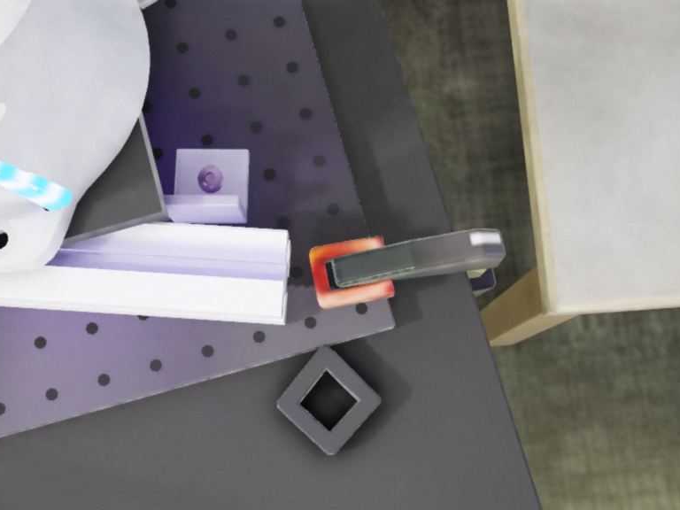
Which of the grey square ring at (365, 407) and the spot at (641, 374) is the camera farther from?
the spot at (641, 374)
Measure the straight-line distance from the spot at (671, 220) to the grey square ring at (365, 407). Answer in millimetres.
~443 mm
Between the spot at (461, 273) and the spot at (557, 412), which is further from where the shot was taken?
the spot at (557, 412)
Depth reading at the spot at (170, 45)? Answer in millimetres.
~459 mm
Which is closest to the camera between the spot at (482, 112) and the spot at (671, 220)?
the spot at (671, 220)
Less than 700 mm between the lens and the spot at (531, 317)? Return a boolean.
false
